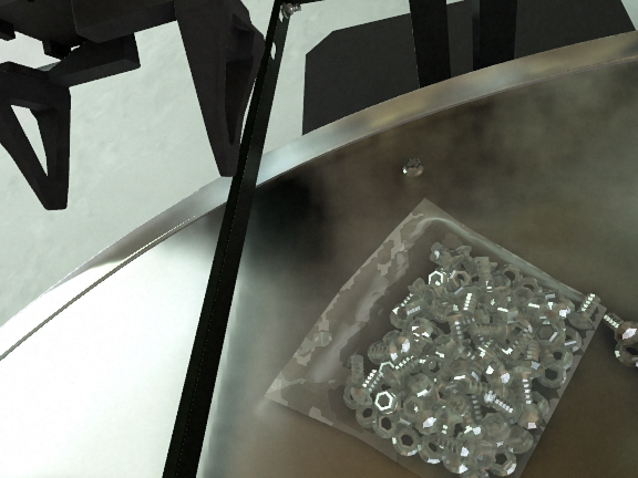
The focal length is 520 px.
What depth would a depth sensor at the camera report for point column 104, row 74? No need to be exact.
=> 30 cm.
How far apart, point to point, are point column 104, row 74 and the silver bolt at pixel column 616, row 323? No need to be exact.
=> 29 cm.
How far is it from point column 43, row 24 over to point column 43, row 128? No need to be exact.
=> 6 cm.
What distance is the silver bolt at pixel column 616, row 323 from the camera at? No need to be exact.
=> 22 cm.
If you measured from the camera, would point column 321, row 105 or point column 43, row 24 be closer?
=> Point column 43, row 24.
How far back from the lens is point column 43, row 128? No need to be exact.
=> 29 cm.
